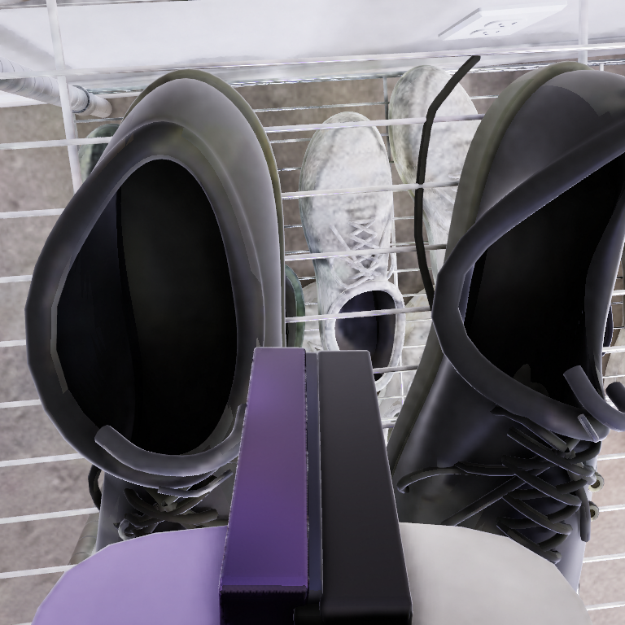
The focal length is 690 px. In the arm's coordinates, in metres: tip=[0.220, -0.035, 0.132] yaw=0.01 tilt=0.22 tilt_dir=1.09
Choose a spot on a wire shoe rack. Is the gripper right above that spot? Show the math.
Wire shoe rack: at (15, 76)
Spot straight below the gripper: (260, 240)
Error right in the image ≈ -0.103 m
Error up in the image ≈ 0.066 m
Image right, in the arm's axes = (cos(yaw), sin(yaw)) = (cos(0.01), sin(0.01)) = (1.000, 0.010)
Image up, in the arm's axes = (-sin(yaw), cos(yaw)) = (-0.010, 1.000)
Move = error right × image right + error up × image up = -0.103 × (1.000, 0.010) + 0.066 × (-0.010, 1.000) = (-0.104, 0.065) m
New position = tip + move = (0.220, -0.035) + (-0.104, 0.065) = (0.116, 0.030) m
Distance to move = √((-0.104)² + 0.065²) = 0.123 m
Lined up (within 0.02 m)? 0.123 ≥ 0.02, so no
